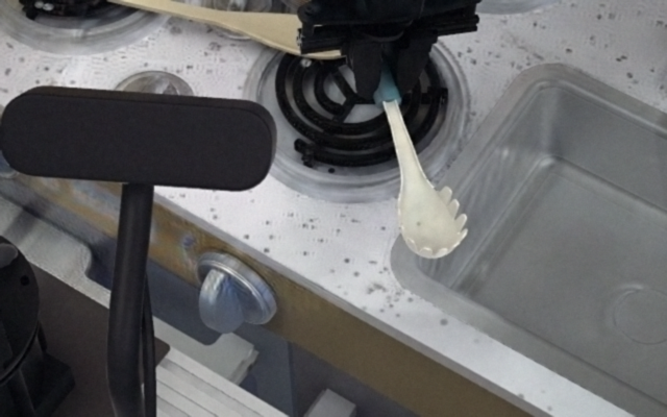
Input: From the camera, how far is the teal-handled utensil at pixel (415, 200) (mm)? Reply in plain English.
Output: Relative to the camera, the teal-handled utensil at pixel (415, 200) sits at a depth of 938 millimeters.
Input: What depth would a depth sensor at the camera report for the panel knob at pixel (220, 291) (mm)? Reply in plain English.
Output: Relative to the camera, the panel knob at pixel (220, 291) sits at a depth of 1036 millimeters.
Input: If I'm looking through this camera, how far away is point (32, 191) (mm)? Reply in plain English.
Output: The image puts point (32, 191) at a depth of 1145 millimeters.
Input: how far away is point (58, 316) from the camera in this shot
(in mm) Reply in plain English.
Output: Seen from the camera, point (58, 316) lies at a depth of 945 millimeters.
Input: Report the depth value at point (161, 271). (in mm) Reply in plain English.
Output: The range from the camera to point (161, 271) is 1119 millimeters.
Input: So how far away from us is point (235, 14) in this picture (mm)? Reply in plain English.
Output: The range from the camera to point (235, 14) is 1068 millimeters.
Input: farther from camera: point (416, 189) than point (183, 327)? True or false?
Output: false
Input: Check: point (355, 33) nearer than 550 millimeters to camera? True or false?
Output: false
